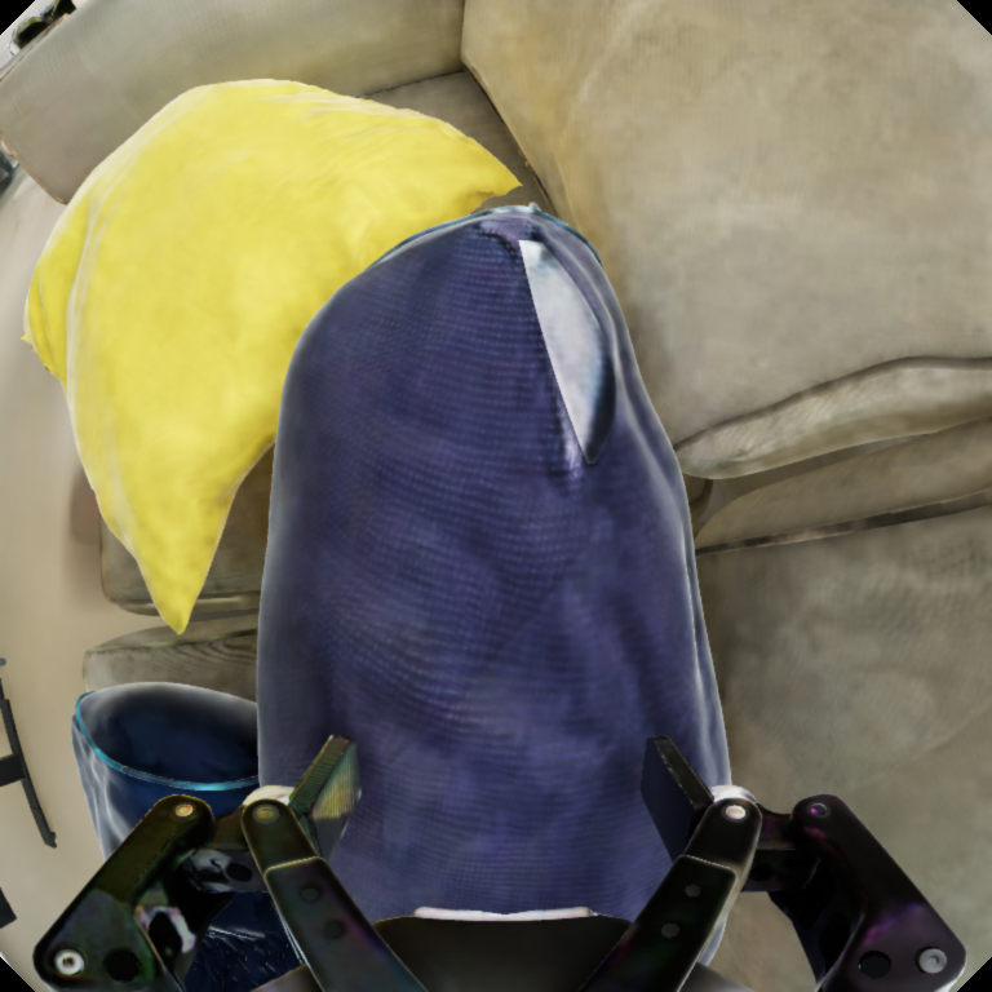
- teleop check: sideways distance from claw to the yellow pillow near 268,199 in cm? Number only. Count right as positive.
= -12.7
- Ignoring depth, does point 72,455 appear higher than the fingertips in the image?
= yes
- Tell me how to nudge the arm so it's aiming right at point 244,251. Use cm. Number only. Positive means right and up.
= [-13.8, +21.3]
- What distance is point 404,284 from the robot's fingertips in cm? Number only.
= 17.4
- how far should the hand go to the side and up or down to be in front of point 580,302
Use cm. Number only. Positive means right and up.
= [+3.4, +15.8]
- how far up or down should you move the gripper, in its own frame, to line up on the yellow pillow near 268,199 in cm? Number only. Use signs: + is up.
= +24.3
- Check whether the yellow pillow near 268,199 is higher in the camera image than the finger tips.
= yes
